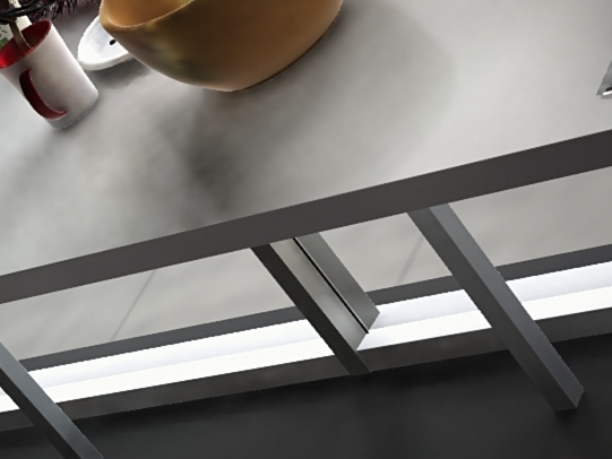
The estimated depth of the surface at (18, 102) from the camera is 8.9 feet.
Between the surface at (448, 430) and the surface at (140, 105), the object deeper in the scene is the surface at (448, 430).
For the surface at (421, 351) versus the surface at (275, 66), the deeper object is the surface at (421, 351).
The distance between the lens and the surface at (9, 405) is 13.4 feet.
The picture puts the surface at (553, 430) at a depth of 10.2 feet.
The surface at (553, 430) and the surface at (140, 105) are 3.1 feet apart.
